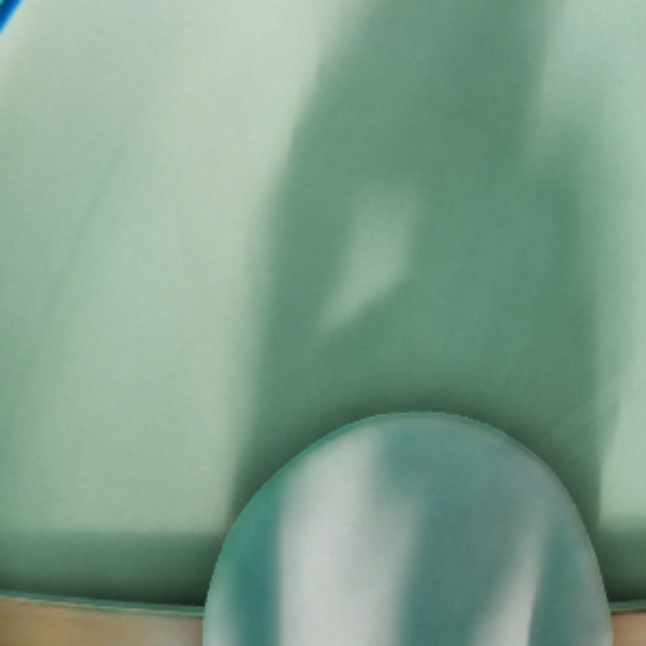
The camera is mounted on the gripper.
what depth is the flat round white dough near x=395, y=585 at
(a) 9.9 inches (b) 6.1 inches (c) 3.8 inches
b

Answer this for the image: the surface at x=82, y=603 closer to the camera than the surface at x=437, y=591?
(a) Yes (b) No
b

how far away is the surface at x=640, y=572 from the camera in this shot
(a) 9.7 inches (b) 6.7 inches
b

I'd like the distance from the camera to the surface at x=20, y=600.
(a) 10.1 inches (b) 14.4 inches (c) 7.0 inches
c

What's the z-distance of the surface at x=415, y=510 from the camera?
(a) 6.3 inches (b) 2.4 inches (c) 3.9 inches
a

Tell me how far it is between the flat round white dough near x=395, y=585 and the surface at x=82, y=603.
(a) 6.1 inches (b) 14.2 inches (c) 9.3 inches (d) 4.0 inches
d

